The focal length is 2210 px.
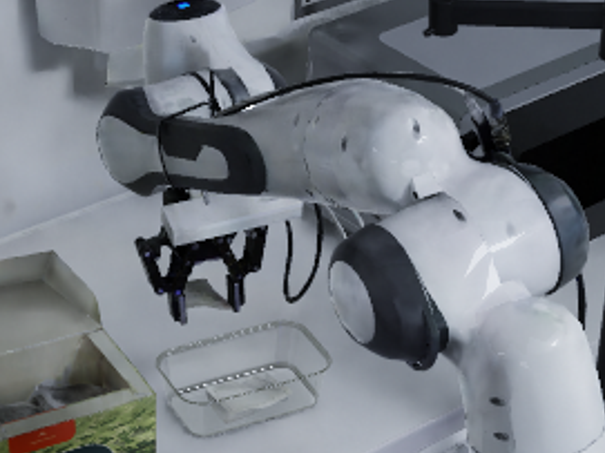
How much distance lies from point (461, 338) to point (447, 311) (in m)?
0.024

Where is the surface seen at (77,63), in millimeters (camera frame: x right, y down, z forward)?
(-265, -191, 2612)

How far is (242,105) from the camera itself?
1884mm

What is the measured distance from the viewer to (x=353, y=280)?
1693 millimetres

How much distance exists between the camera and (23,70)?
256.5 centimetres

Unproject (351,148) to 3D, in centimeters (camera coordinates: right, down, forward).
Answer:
(3.9, -6.2, 175.8)

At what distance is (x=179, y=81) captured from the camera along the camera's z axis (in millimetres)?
2032

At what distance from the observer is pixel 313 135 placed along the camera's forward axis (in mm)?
1804

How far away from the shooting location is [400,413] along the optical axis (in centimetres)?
239.1

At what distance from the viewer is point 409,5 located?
8.706 feet

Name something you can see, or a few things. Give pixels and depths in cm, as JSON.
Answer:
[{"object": "clear food box", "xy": [255, 349], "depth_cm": 243.5}]

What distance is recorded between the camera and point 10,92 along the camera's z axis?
8.421 ft

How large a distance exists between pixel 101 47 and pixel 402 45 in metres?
0.353

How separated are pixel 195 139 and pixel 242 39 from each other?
34.51 inches
